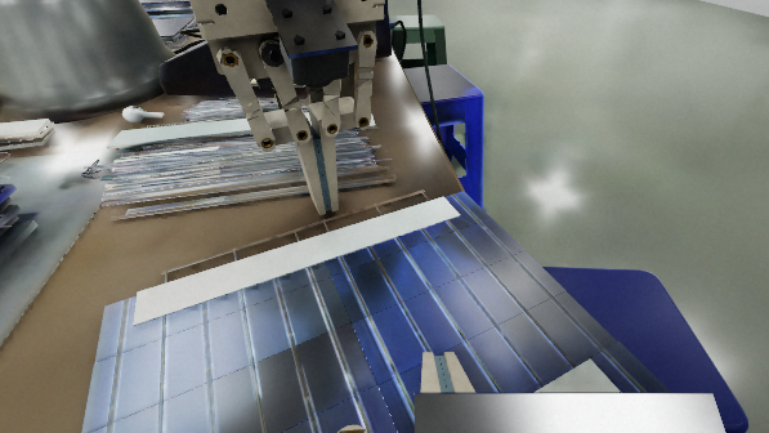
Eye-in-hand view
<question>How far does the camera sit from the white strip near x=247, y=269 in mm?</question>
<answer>about 198 mm</answer>
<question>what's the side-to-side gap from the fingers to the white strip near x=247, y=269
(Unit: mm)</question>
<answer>100 mm to the left</answer>
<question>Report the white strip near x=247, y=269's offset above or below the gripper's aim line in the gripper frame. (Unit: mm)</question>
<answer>35 mm up</answer>
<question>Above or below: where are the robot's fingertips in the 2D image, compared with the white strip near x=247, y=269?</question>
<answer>below</answer>
